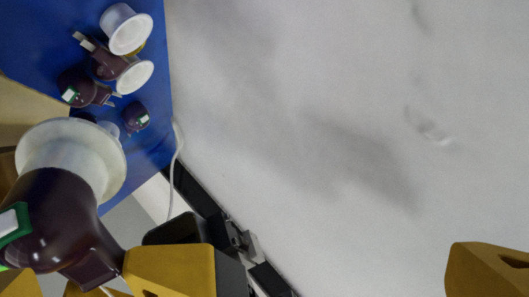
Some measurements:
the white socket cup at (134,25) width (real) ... 4.3 centimetres
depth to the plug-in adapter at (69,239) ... 15.3 centimetres
